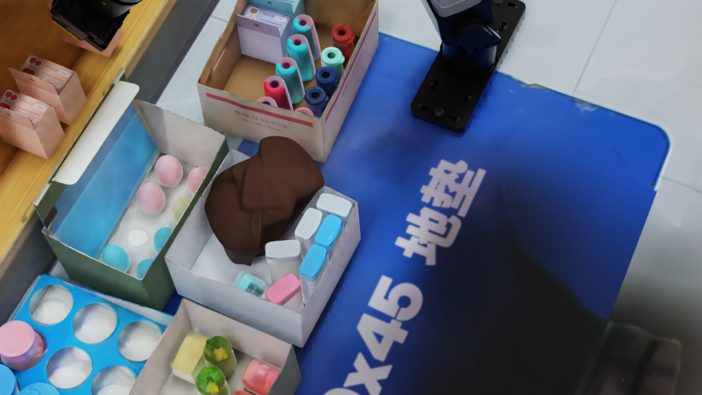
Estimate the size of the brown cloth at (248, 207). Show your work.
Physical size: about 13.1 cm
Edges: (215, 235), (311, 157)
Apparent size = sqrt((311 - 215)^2 + (235 - 157)^2) = 124 px
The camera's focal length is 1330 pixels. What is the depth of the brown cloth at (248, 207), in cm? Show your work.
Distance = focal length * physical size / apparent size = 1330 * 13.1 / 124 = 140.5 cm
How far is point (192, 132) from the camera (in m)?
1.456
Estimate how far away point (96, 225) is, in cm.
144.2
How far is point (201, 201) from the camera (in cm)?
141.4
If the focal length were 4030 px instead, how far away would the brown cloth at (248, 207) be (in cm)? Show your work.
Distance = focal length * physical size / apparent size = 4030 * 13.1 / 124 = 425.8 cm
